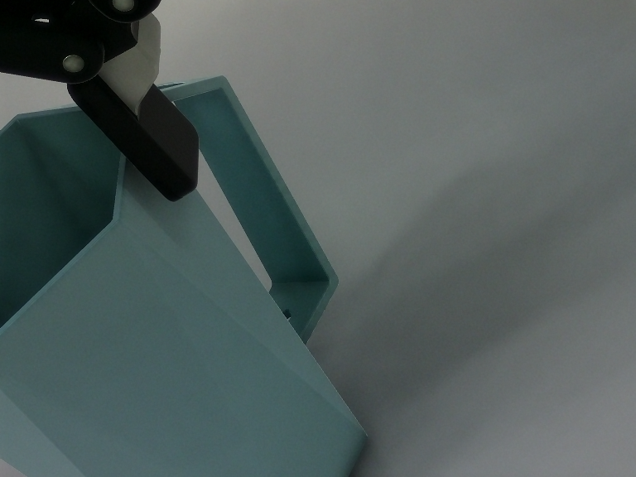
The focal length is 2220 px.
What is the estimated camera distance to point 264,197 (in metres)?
0.564

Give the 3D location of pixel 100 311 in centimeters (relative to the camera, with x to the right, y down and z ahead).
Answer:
(-4.7, 1.6, 48.5)

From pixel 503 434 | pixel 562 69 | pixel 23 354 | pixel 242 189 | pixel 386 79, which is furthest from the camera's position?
pixel 386 79

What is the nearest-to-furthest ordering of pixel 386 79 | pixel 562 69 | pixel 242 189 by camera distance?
pixel 242 189, pixel 562 69, pixel 386 79

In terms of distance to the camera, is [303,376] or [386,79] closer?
[303,376]

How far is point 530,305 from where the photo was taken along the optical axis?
54.9 cm

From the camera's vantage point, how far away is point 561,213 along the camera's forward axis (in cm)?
56.5

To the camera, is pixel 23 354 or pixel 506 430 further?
pixel 506 430

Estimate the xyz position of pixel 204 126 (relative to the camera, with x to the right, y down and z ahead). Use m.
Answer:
(-0.029, -0.028, 0.561)

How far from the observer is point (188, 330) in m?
0.497

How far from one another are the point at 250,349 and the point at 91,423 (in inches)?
1.68

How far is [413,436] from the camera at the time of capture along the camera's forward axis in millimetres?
542

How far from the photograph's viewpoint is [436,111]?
2.069 ft

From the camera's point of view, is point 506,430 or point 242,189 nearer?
point 506,430

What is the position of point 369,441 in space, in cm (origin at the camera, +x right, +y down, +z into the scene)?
(1.3, 5.0, 55.1)

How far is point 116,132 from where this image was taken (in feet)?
1.564

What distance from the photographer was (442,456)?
0.531 metres

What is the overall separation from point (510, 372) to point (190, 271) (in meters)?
0.087

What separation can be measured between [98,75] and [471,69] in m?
0.188

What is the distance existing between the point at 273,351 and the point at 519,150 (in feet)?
0.357

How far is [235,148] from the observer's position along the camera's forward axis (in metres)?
0.559

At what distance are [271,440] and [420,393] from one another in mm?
48

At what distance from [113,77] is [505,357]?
0.130 m
